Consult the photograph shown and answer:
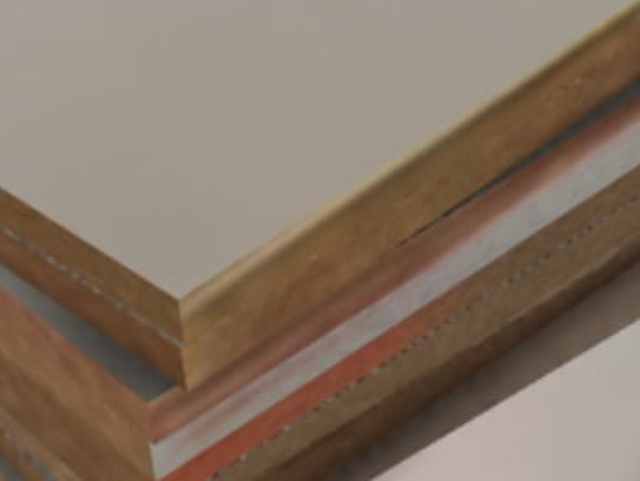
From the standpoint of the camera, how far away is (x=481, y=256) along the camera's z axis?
0.42 metres

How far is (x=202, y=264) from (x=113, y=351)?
34mm

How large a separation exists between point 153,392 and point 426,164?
84mm

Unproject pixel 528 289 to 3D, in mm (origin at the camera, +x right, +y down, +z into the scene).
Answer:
(56, 13, 447)

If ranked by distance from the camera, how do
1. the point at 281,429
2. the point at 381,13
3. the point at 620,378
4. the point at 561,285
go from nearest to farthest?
the point at 620,378 < the point at 281,429 < the point at 381,13 < the point at 561,285

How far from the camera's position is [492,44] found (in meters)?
0.41

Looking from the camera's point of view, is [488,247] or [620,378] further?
[488,247]

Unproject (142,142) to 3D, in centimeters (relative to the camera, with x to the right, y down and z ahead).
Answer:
(-4.1, -2.3, 38.8)

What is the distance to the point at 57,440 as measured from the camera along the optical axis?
40.9cm

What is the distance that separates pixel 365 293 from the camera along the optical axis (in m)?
0.39

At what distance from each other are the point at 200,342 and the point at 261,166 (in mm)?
47

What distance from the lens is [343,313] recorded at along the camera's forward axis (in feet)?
1.28

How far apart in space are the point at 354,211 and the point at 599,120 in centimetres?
8.8

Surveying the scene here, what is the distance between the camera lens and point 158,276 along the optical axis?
1.144 feet

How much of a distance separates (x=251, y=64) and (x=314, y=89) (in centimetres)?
2.0

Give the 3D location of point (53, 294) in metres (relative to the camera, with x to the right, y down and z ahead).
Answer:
(-0.060, 0.012, 0.382)

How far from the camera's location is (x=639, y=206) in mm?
467

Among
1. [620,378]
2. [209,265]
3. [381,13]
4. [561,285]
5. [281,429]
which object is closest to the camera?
[209,265]

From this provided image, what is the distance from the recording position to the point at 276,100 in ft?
1.31

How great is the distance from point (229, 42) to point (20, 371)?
9.6 centimetres

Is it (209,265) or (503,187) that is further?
(503,187)

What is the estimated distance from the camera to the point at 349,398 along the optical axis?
0.41m
